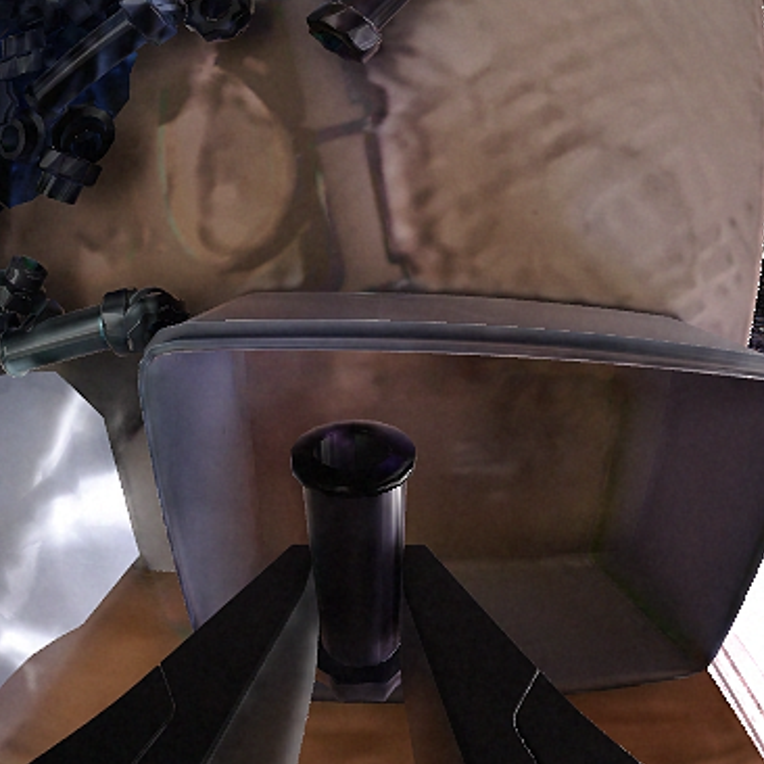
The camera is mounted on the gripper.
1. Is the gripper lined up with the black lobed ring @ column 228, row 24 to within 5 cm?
no
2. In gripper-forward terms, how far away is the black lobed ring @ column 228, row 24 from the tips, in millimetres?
64
